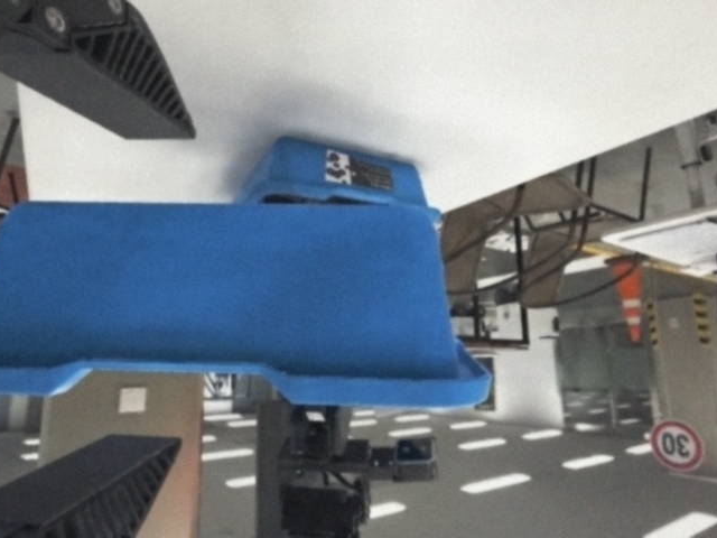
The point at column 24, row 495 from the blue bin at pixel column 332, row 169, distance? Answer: 18.2 inches
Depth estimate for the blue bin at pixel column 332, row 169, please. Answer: 21.4 inches
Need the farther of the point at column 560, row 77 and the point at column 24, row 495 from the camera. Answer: the point at column 560, row 77
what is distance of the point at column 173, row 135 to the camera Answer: 6.4 inches
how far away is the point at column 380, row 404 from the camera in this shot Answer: 6.5 inches
